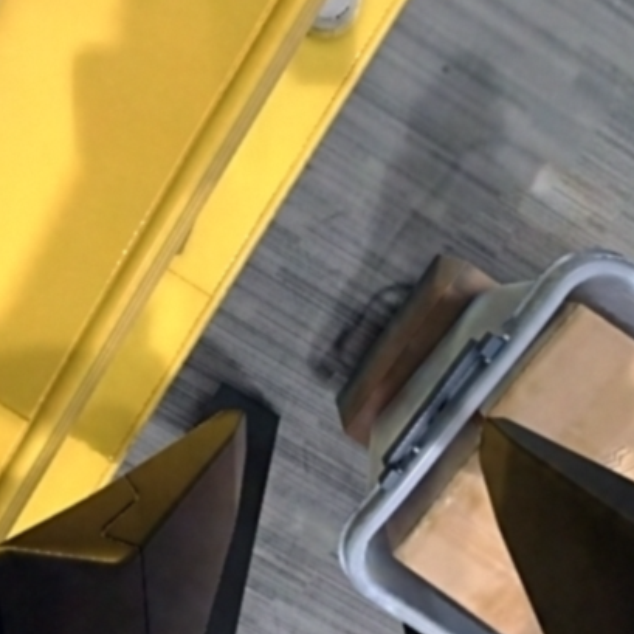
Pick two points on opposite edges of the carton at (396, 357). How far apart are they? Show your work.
Real size ≈ 35.4 cm
Edge pixels: (342, 426), (471, 265)
Size in pixels = √((471 - 342)² + (426 - 265)²) = 206 px
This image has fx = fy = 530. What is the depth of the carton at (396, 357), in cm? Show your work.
Distance = focal length · real size / size in pixels = 530 · 35.4 / 206 = 91.1 cm
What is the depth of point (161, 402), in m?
1.102
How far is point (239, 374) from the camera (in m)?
1.091
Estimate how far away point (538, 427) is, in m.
0.545
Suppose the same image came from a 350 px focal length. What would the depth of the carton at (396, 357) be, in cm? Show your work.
Distance = focal length · real size / size in pixels = 350 · 35.4 / 206 = 60.1 cm
